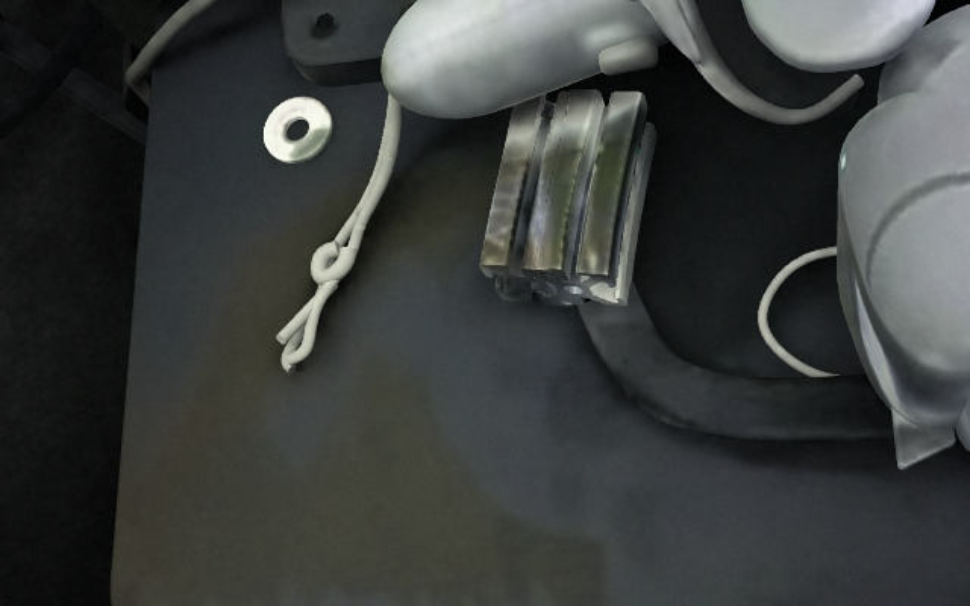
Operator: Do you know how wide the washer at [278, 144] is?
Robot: 19 mm.
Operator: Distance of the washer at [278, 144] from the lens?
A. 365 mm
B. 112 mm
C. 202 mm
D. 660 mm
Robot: A. 365 mm
